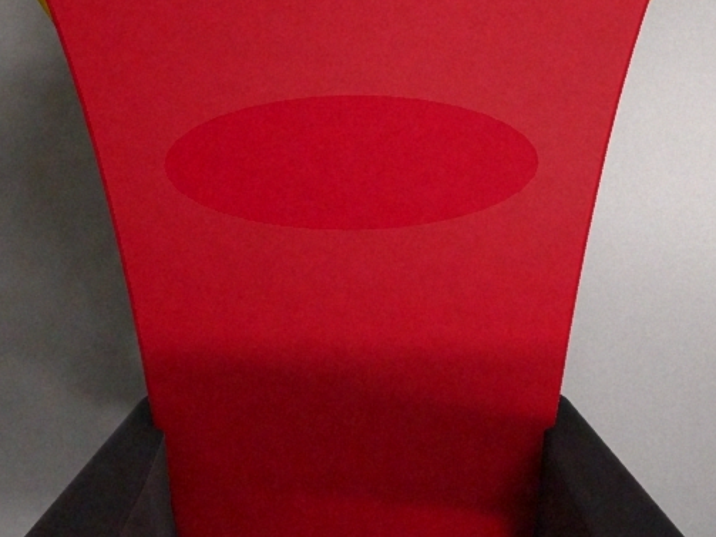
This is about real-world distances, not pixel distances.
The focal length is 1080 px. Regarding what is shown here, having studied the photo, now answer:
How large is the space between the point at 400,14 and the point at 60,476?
0.138 m

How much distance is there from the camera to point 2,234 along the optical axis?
0.599ft

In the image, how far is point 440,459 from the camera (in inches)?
3.62

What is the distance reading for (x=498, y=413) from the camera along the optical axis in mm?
90

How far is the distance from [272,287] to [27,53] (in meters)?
0.108

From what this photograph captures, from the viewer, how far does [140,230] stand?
84mm

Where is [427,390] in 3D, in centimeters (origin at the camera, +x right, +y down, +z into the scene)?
(0.6, 1.0, 8.9)

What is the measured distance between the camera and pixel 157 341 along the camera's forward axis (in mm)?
87

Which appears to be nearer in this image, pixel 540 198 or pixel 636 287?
pixel 540 198

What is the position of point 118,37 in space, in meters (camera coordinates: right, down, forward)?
(-0.018, -0.017, 0.080)

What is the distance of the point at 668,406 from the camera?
192 mm

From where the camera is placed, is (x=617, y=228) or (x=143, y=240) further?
(x=617, y=228)

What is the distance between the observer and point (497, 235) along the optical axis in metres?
0.084

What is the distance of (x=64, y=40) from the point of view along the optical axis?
0.080 meters

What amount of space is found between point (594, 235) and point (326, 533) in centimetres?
10.3

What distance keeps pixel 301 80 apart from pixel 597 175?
0.024 meters
